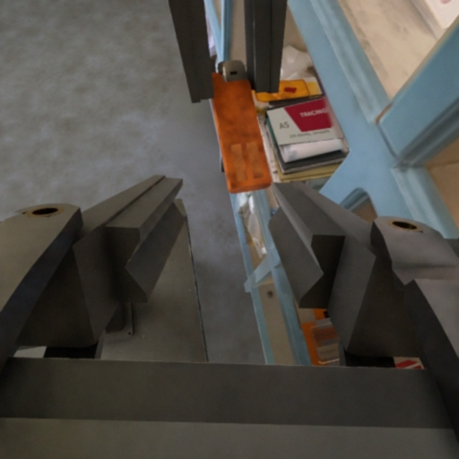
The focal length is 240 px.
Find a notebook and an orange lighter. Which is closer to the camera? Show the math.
Notebook: pixel (298, 165), depth ≈ 56.2 cm
Orange lighter: pixel (237, 137), depth ≈ 13.2 cm
Compare the depths: 13.2 < 56.2
Closer: orange lighter
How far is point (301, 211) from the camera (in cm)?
7.1
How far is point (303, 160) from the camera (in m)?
0.562
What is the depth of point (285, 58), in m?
0.702
